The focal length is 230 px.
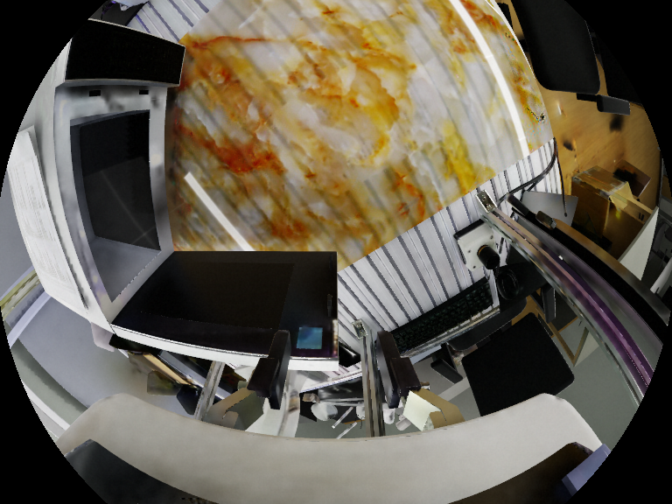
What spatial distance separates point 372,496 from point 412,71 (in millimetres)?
471

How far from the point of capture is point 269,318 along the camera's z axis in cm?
29.0

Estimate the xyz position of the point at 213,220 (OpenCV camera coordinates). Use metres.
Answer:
(-0.259, -0.066, 0.446)

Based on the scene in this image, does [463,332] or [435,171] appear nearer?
[435,171]

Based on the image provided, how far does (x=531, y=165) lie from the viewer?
14.70 inches

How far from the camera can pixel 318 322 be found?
11.29 inches

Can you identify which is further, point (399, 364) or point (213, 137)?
point (213, 137)

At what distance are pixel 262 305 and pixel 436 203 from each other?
0.364 meters

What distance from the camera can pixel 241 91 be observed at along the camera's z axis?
31.8 centimetres

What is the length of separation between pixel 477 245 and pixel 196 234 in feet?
1.967

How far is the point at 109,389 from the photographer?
0.831m

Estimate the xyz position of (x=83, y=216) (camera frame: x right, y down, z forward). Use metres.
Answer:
(-0.632, -0.089, 0.335)

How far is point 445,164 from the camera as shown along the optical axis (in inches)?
15.17

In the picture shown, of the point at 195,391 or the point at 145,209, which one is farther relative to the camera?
the point at 195,391

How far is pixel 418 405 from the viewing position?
0.085 metres

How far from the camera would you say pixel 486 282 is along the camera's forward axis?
0.515 m

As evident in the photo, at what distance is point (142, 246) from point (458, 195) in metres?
0.691

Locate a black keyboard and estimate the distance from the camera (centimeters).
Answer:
[446, 316], 56.7 centimeters
